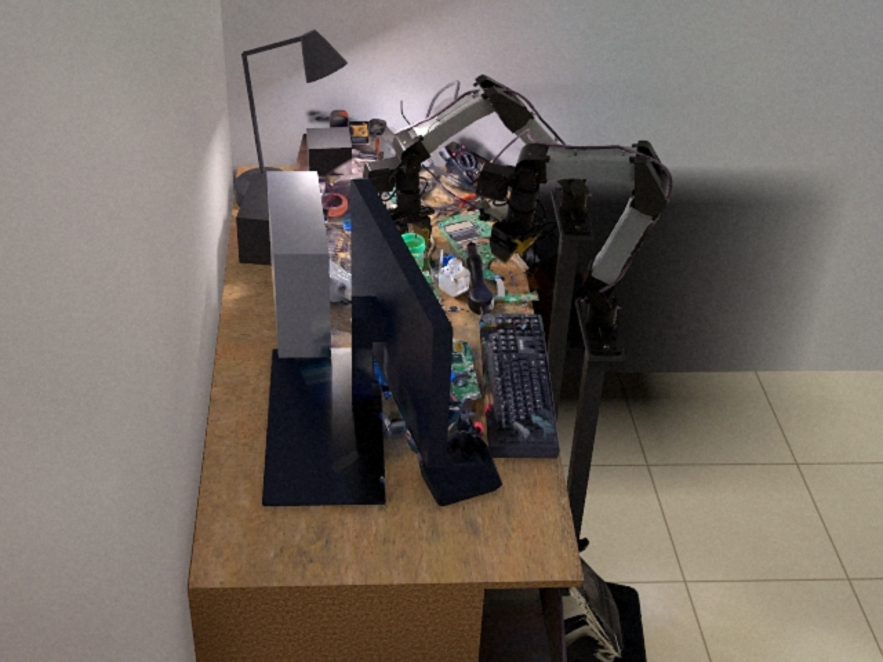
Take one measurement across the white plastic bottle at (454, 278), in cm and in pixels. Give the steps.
Actual size: about 8.7 cm
Edge pixels: (454, 258), (454, 296)
Apparent size = 296 - 258 = 38 px
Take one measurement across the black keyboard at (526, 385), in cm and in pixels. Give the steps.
Actual size: about 13.6 cm
Edge pixels: (484, 389), (550, 384)
Apparent size = sqrt((550 - 484)^2 + (389 - 384)^2) = 66 px
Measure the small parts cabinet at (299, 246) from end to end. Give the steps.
Actual size: about 41.5 cm
Edge pixels: (295, 171), (305, 356)
Apparent size = sqrt((305 - 295)^2 + (356 - 171)^2) = 185 px
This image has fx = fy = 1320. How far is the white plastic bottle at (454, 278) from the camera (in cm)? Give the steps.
Depth = focal length * actual size / apparent size = 1320 * 8.7 / 38 = 302.2 cm
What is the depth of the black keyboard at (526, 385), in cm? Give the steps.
Depth = focal length * actual size / apparent size = 1320 * 13.6 / 66 = 272.0 cm
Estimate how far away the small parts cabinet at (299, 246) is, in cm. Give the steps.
Depth = focal length * actual size / apparent size = 1320 * 41.5 / 185 = 296.1 cm
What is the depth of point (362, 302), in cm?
254.1
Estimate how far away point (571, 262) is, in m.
3.345
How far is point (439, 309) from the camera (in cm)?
226.0
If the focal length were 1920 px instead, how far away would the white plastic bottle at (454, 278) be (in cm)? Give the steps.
Depth = focal length * actual size / apparent size = 1920 * 8.7 / 38 = 439.6 cm
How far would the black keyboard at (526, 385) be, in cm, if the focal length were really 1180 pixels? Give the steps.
Depth = focal length * actual size / apparent size = 1180 * 13.6 / 66 = 243.2 cm
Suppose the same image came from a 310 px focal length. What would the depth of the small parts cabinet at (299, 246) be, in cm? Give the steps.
Depth = focal length * actual size / apparent size = 310 * 41.5 / 185 = 69.5 cm
